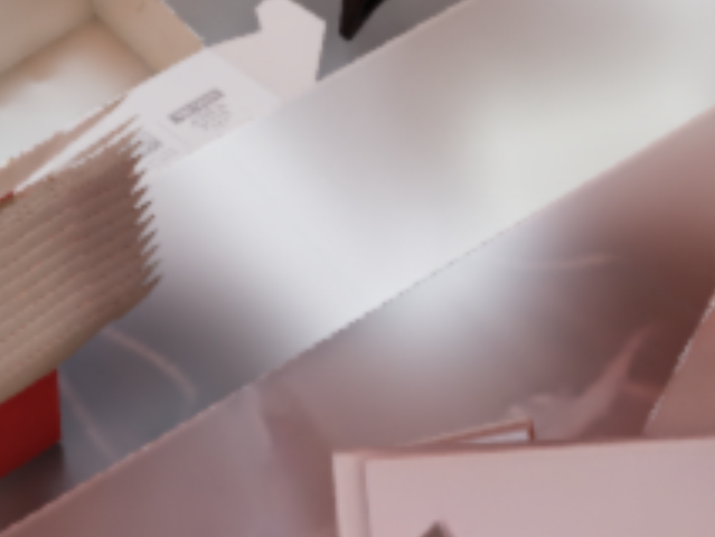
Query: I'd like to know the distance between the spot at (303, 41) and the spot at (474, 521). (Unit: cm)
Result: 74
Query: In this picture, how far from the camera is the spot at (303, 41), in cm?
Result: 186
Query: Determine whether the spot at (491, 461) or the spot at (253, 105) is closer to the camera.
Result: spot at (491, 461)
Query: I'm trying to tell which is farther from the camera, the spot at (474, 521) or the spot at (31, 297).
Result: spot at (31, 297)
Query: Need depth of the spot at (5, 62) from the camera. (Unit: cm)
Result: 197
Query: If you measured straight from the spot at (8, 189) to the spot at (31, 297) with a ruler, what would you get, in cm?
Result: 6
